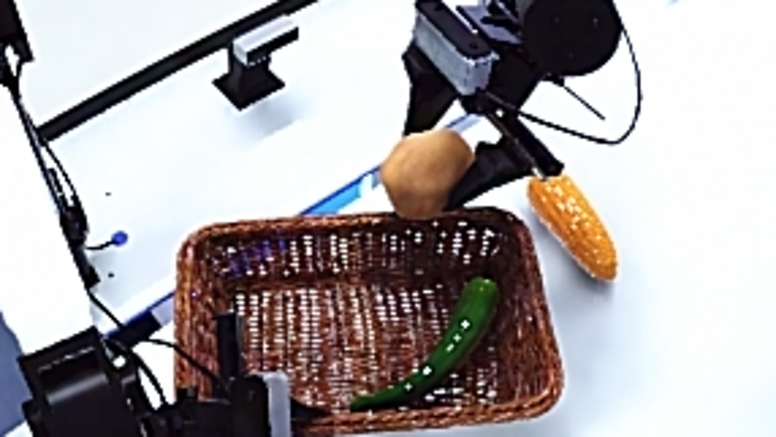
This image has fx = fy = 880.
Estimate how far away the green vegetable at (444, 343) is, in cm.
71.8
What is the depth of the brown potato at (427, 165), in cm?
66.2
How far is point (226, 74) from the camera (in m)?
0.988
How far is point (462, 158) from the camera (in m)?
0.655
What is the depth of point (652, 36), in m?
1.033
